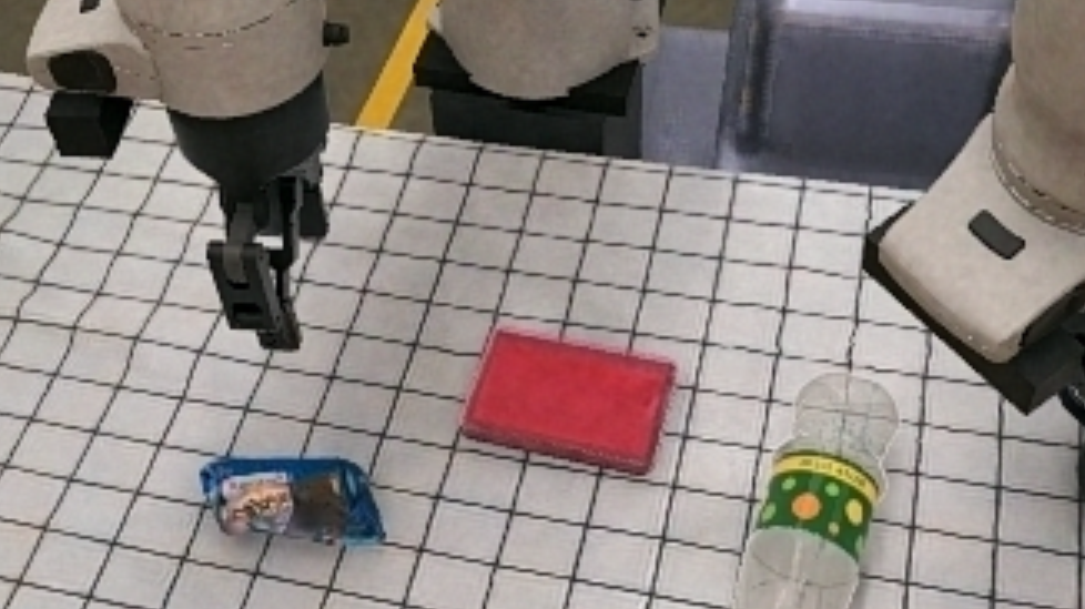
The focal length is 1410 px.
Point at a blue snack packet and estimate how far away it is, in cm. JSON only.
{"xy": [331, 490], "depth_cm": 84.0}
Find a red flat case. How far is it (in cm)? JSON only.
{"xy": [574, 397], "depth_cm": 89.7}
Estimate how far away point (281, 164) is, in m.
0.65
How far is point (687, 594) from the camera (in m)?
0.83
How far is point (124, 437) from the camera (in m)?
0.93
